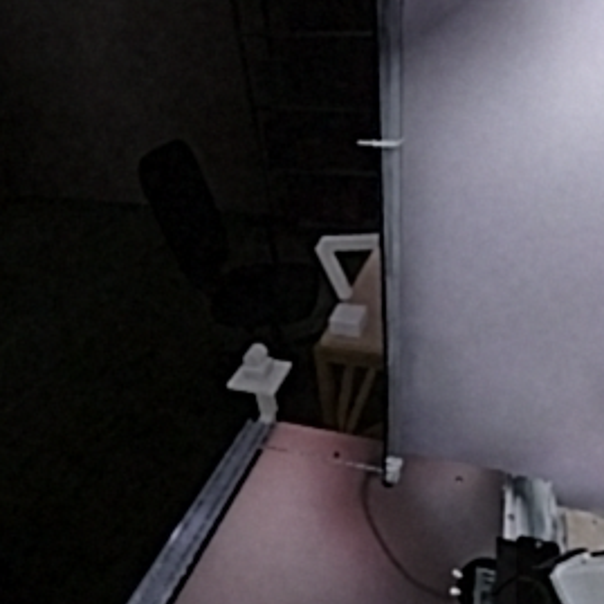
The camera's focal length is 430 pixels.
- Is the spot at x=497, y=165 more distant from the camera than 100 centimetres? Write 1 for yes and 0 for no.
- 0
- Camera distance of the spot at x=416, y=169 in cm? Round it. Don't use digits.
- fifty-five centimetres
- how far the spot at x=497, y=165 from the spot at x=376, y=403
Answer in cm. Round it. Don't use digits.
- one hundred sixty-four centimetres
- How far from the camera would you say the spot at x=510, y=315 is in cm? Round it. Don't use digits.
- sixty centimetres
